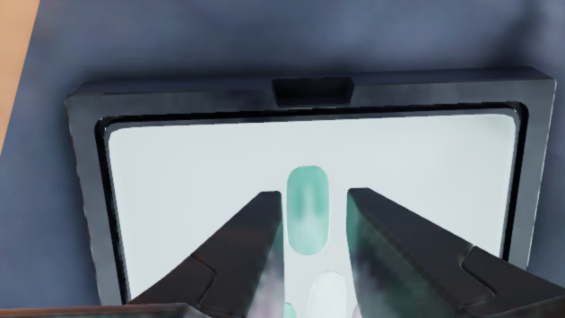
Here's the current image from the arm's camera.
**depth of the green press-on nail at (315,225)**
11.5cm

**Need depth of the spot at (53,210) from the camera.**
12.5cm

**I want to know how far the spot at (464,38) is from the camera.**
11.4cm

**Quick one: depth of the long pale press-on nail at (332,296)?**
12.1cm

**How far apart are the green press-on nail at (315,225) and the long pale press-on nail at (332,296) in real space, point to point?**
1.8cm

**Depth of the spot at (282,61) from the viewer?**
11.5cm

